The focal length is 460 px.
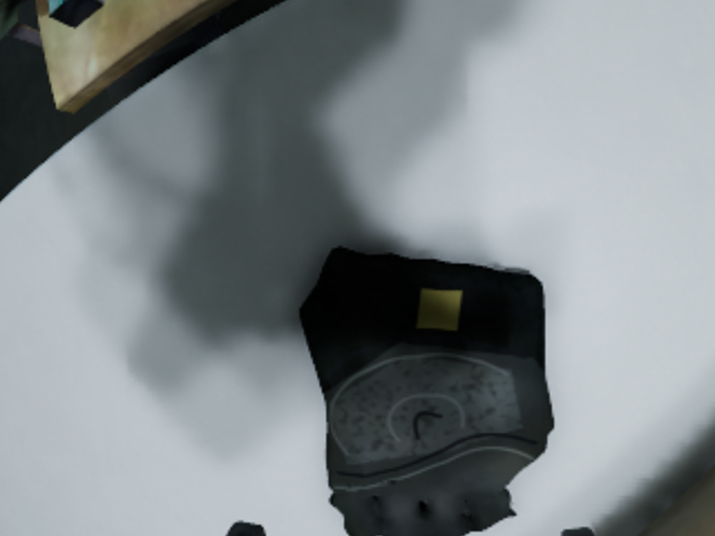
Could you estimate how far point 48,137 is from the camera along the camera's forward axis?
119.3cm

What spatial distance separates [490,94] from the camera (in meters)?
0.181

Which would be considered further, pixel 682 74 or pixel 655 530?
pixel 655 530

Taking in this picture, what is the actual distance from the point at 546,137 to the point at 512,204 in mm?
33

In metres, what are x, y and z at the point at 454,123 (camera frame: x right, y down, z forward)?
(0.041, -0.061, 0.185)

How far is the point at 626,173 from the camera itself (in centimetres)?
17.6

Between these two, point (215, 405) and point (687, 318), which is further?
point (215, 405)

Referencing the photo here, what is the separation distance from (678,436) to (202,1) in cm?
46.0

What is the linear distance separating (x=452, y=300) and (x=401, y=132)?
0.244ft

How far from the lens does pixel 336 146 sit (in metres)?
0.195

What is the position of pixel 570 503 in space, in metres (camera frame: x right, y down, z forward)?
(0.108, 0.130, 0.206)

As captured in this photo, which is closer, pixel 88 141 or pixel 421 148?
pixel 421 148

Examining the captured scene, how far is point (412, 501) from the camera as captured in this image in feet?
0.673

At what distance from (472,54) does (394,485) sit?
0.661 feet

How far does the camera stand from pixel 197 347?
22.2cm

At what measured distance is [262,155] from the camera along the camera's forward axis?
0.201 metres

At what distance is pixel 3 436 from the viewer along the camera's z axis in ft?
0.880
